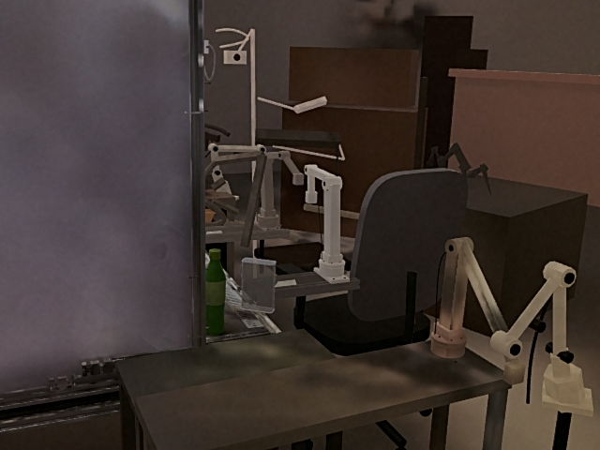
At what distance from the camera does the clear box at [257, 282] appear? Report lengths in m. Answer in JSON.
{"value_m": 1.87}

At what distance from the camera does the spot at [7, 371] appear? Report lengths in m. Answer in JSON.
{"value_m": 1.51}

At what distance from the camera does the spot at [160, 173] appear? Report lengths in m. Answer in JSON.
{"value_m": 1.53}

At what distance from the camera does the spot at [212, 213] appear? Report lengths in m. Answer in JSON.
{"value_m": 3.16}

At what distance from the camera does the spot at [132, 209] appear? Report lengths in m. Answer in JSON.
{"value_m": 1.53}

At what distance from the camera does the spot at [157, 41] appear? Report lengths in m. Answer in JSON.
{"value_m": 1.45}

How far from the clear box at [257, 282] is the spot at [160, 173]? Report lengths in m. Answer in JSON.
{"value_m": 0.49}

